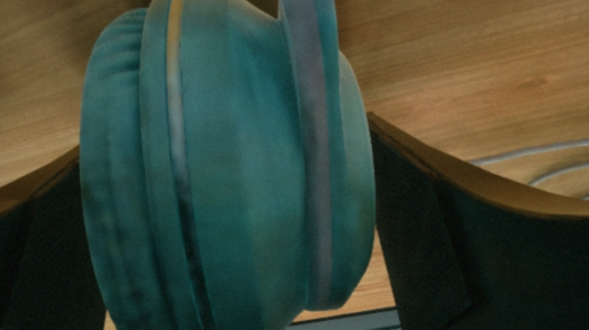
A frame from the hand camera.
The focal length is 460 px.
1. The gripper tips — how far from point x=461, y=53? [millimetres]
71
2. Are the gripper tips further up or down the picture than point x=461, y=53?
down
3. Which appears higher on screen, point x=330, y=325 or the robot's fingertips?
the robot's fingertips
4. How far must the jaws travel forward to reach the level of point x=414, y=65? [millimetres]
12
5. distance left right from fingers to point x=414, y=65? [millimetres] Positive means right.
55
